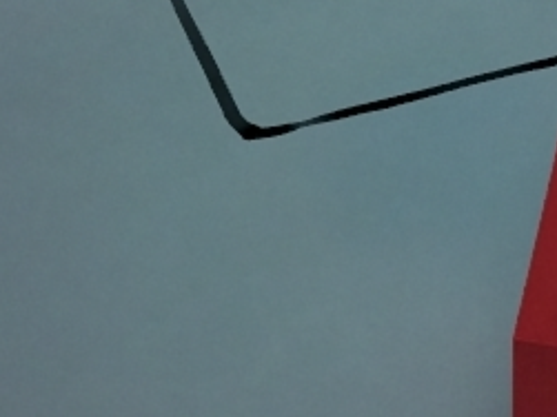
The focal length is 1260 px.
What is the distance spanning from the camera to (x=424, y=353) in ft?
0.582

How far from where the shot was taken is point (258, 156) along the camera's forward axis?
0.703ft

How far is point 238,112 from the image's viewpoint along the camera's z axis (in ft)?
0.735

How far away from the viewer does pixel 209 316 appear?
18.8cm

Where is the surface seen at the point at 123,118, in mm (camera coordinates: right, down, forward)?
(-27, -16, 226)

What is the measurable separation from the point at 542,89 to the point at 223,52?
0.199ft

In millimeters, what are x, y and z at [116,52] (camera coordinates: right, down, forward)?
(-30, -30, 242)

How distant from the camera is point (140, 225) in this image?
0.205 metres

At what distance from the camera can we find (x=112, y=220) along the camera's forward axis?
0.677ft

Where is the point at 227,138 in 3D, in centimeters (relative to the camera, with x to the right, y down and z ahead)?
(-0.9, -1.2, 21.9)

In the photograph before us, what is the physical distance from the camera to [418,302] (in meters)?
0.185

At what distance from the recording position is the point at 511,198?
0.653 feet

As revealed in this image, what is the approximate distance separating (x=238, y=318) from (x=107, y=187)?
0.039 metres

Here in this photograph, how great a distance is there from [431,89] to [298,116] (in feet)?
0.080

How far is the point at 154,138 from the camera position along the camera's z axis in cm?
22.1
